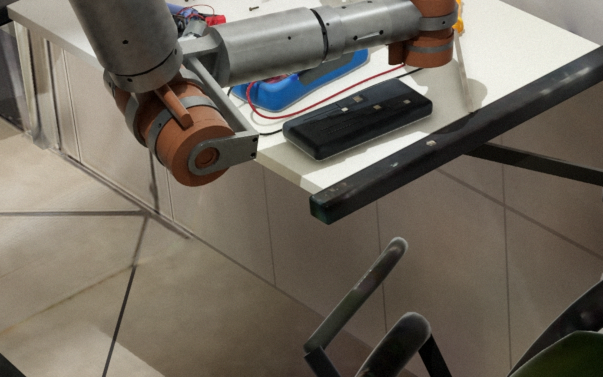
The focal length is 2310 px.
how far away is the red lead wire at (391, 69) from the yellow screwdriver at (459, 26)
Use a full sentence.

The estimated distance from the red lead wire at (391, 69) to the yellow screwdriver at (459, 26) is 0.10 meters.

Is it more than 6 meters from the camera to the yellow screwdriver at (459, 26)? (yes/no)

no

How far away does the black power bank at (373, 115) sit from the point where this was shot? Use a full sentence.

The black power bank at (373, 115) lies at roughly 2.31 meters from the camera.

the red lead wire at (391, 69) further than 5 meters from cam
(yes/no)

no

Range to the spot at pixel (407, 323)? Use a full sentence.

The spot at pixel (407, 323) has a depth from the camera of 2.25 meters.

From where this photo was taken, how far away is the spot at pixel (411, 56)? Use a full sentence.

The spot at pixel (411, 56) sits 2.21 meters from the camera.

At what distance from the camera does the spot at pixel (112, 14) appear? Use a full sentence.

The estimated depth of the spot at pixel (112, 14) from the camera is 1.90 meters.

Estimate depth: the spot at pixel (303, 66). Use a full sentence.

The spot at pixel (303, 66) has a depth from the camera of 2.14 meters.

